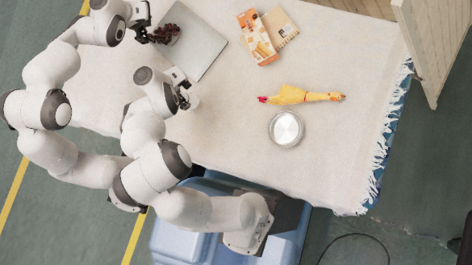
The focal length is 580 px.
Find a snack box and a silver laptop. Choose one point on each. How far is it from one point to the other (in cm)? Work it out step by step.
Snack box: at (254, 35), depth ≈ 215.8 cm
Silver laptop: at (191, 53), depth ≈ 227.0 cm
Gap across the image ≈ 26.4 cm
Depth gap = 227.0 − 215.8 = 11.2 cm
Distance = √(gap across the image² + depth gap²) = √(26.4² + 11.2²) = 28.7 cm
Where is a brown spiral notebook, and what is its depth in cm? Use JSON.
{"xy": [283, 29], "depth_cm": 218.3}
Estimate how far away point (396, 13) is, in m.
1.19
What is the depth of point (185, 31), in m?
2.29
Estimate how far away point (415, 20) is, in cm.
141.9
